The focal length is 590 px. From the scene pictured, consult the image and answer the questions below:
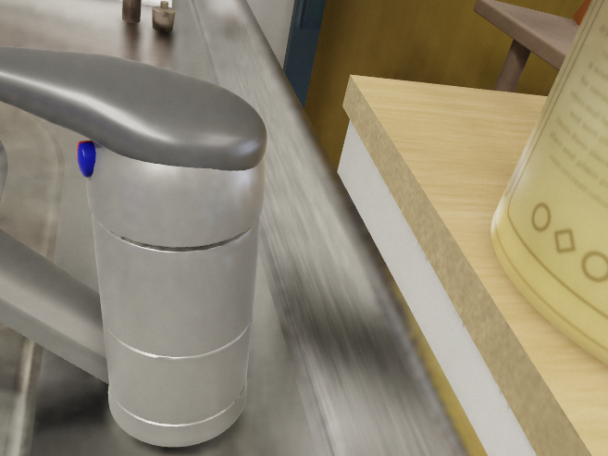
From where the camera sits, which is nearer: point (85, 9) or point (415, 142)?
point (415, 142)

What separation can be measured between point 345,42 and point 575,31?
0.422 m

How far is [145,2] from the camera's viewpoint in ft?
1.713

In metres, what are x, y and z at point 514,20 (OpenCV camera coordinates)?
(0.352, -0.346, 0.992)

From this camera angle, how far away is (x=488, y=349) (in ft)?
0.863

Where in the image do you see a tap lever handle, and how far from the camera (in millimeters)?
[171, 134], 128 millimeters

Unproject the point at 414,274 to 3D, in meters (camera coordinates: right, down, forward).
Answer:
(0.064, 0.027, 0.344)

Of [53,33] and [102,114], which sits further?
[53,33]

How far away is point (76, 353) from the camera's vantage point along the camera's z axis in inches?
6.99

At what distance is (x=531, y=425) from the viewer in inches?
9.13

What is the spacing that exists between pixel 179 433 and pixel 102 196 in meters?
0.081

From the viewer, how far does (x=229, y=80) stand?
1.231 ft

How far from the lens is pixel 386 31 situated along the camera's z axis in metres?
1.204

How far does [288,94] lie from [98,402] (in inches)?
5.65

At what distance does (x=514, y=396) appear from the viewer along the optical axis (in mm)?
244

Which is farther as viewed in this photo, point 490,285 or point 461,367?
point 461,367

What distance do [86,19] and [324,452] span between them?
0.401 meters

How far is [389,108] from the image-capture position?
1.361 ft
